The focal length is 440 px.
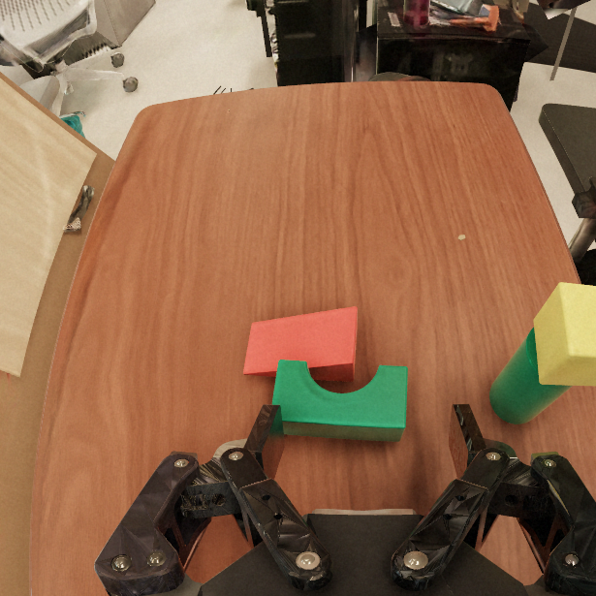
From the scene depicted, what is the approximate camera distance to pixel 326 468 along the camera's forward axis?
0.663 feet

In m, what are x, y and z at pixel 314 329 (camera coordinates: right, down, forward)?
(0.008, 0.016, 0.221)

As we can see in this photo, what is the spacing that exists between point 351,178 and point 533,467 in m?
0.23

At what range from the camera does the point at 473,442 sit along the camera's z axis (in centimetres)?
14.3

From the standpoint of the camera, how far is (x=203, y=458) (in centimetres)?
21.2

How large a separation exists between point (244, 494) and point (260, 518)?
12mm

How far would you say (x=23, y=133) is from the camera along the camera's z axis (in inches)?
12.19

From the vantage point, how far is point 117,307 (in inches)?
10.50

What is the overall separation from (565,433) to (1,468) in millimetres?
347

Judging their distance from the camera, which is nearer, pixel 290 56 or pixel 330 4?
pixel 330 4

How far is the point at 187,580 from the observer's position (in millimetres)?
99

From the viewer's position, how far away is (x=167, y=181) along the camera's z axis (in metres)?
0.32

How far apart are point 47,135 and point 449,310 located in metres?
0.36

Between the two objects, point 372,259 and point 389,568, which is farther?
point 372,259

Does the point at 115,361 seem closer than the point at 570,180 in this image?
Yes

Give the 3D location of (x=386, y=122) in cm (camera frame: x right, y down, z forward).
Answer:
(6.7, -14.1, 32.7)

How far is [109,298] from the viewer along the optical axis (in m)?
0.27
